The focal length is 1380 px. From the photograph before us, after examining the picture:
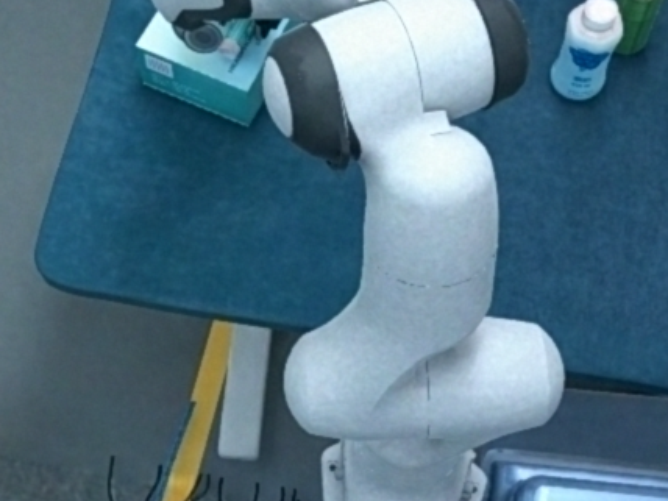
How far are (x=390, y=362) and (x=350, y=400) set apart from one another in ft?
0.213

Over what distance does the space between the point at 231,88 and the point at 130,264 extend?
0.257 metres

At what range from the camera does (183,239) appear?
1.742 metres

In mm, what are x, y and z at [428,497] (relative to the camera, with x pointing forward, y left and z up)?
(1495, -98, -260)

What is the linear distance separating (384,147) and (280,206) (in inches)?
26.48

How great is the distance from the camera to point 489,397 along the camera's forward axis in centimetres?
126.7

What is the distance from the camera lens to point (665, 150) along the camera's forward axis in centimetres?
180.0

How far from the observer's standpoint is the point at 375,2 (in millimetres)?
1128

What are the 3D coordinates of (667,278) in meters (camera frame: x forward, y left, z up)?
(1.730, -0.400, -0.033)

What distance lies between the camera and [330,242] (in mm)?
1743

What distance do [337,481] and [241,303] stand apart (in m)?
0.253

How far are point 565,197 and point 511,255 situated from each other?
0.107 m

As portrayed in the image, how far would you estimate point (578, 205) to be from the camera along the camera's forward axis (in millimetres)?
1768

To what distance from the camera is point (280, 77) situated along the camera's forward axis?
108.5cm

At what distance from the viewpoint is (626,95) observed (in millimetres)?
1832

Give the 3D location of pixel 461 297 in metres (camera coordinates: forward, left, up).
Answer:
(1.154, -0.103, -0.038)

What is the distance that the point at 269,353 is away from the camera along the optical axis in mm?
2455

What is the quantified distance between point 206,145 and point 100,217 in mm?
169
